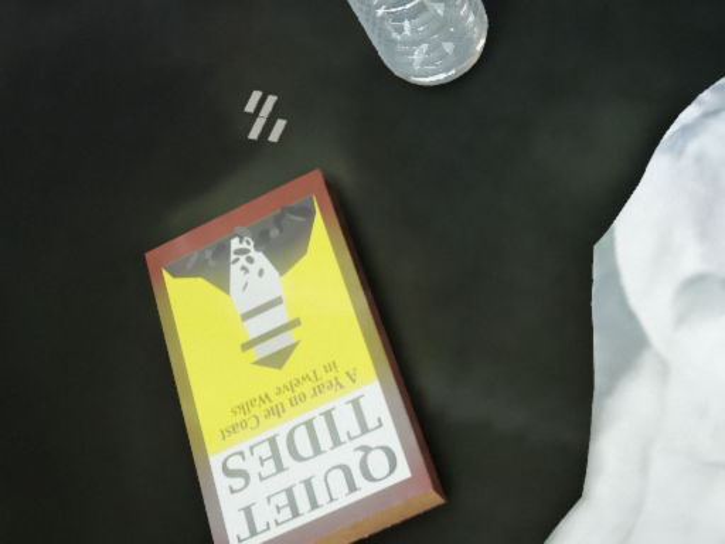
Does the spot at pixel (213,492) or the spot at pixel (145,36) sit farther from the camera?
spot at pixel (145,36)
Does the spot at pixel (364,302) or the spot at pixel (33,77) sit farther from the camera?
spot at pixel (33,77)
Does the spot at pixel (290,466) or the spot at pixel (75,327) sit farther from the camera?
spot at pixel (75,327)
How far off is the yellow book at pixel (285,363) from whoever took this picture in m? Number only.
0.60
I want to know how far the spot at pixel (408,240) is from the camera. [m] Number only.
0.63
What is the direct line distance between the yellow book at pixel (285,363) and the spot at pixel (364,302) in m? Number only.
0.05
